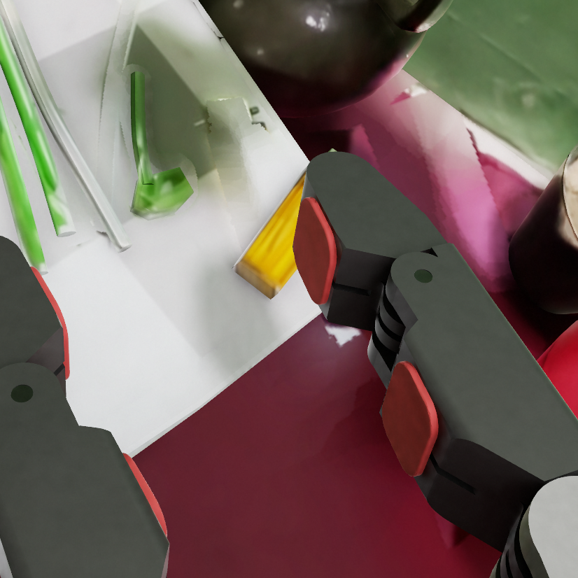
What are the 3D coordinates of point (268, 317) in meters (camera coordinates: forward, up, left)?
(0.446, -0.012, 0.009)

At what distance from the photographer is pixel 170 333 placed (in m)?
0.423

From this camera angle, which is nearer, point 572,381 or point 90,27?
point 90,27

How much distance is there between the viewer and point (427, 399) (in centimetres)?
30.3

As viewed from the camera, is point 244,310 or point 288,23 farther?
point 288,23

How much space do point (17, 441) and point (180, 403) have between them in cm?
14.4

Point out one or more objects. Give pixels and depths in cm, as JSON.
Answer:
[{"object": "thin green rod", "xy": [38, 148], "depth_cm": 42.0}, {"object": "thin translucent rod", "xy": [84, 171], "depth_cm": 42.3}]

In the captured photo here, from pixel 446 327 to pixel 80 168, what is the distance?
180mm

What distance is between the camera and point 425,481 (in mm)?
319

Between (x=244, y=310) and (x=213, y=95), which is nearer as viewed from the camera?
(x=244, y=310)

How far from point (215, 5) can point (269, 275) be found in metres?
0.276

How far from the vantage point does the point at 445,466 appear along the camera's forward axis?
0.305 meters

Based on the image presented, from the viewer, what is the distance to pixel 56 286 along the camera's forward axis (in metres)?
0.409

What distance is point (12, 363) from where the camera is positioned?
0.291 metres

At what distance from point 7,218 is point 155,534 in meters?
0.190

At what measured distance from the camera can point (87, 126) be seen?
1.445ft

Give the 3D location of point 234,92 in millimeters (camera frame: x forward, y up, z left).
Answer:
(481, 92, 25)

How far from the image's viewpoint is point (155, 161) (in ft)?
1.473
